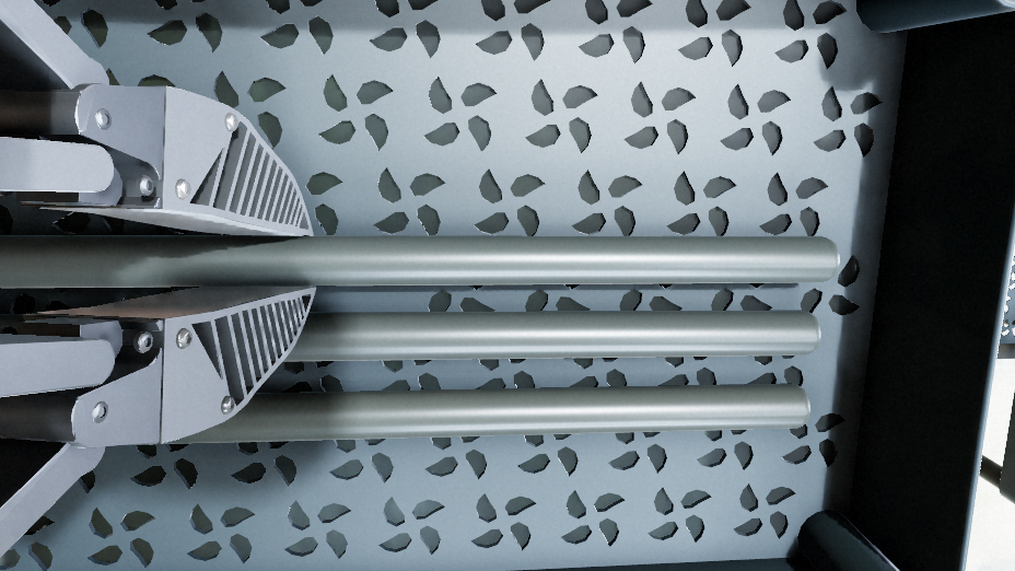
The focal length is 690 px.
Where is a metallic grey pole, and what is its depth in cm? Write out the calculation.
Pixel: (511, 407)
Edges: (484, 388), (485, 436)
Apparent size = sqrt((485 - 484)^2 + (436 - 388)^2) = 48 px
Actual size: about 1.3 cm
Depth = focal length * actual size / apparent size = 690 * 1.3 / 48 = 18.7 cm
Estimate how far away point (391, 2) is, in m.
0.186
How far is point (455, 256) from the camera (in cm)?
18.1
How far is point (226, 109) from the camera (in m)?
0.142
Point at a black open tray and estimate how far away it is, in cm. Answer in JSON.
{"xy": [874, 364], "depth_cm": 21.4}
